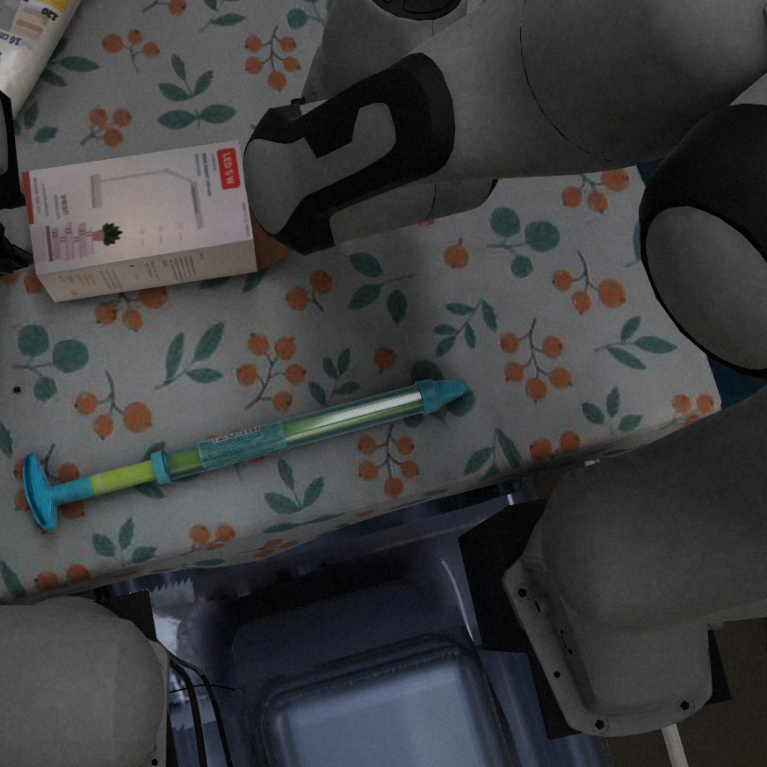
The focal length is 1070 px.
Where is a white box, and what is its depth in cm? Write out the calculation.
Position in the image: (76, 242)
Edges: (148, 153), (168, 285)
Size in the image = √((168 − 148)² + (285 − 153)²) = 134 px
Actual size ≈ 12.6 cm
Depth = focal length × actual size / size in the image = 1070 × 12.6 / 134 = 100.6 cm
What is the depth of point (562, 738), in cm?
129.1
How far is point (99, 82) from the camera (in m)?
1.095
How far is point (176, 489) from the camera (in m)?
1.007
